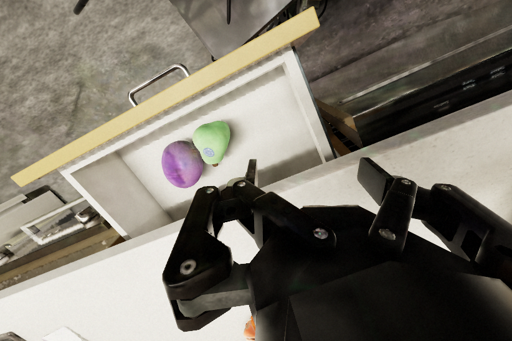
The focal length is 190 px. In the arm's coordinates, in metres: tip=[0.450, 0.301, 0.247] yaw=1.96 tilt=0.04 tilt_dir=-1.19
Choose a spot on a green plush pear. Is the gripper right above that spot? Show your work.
Green plush pear: at (207, 139)
Where the gripper would land: (290, 117)
Error right in the picture ≈ -0.134 m
Error up in the picture ≈ -0.019 m
Picture right, in the arm's axes = (cos(yaw), sin(yaw)) = (cos(1.96), sin(1.96)) = (-0.379, 0.925)
Picture up, in the arm's axes = (-sin(yaw), cos(yaw)) = (-0.925, -0.379)
Move = error right · picture right + error up · picture up = -0.134 · (-0.379, 0.925) + (-0.019) · (-0.925, -0.379) = (0.068, -0.117) m
Target = tip + move = (0.450, 0.301) + (0.068, -0.117) = (0.518, 0.184) m
Distance to move = √(0.068² + (-0.117)²) = 0.135 m
Lined up (within 0.02 m)? 0.135 ≥ 0.02, so no
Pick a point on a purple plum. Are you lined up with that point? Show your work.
Purple plum: at (176, 158)
Where the gripper would land: (290, 117)
Error right in the picture ≈ -0.194 m
Error up in the picture ≈ -0.054 m
Picture right, in the arm's axes = (cos(yaw), sin(yaw)) = (cos(1.96), sin(1.96)) = (-0.379, 0.925)
Picture up, in the arm's axes = (-sin(yaw), cos(yaw)) = (-0.925, -0.379)
Move = error right · picture right + error up · picture up = -0.194 · (-0.379, 0.925) + (-0.054) · (-0.925, -0.379) = (0.123, -0.159) m
Target = tip + move = (0.450, 0.301) + (0.123, -0.159) = (0.573, 0.142) m
Distance to move = √(0.123² + (-0.159)²) = 0.201 m
Lined up (within 0.02 m)? 0.201 ≥ 0.02, so no
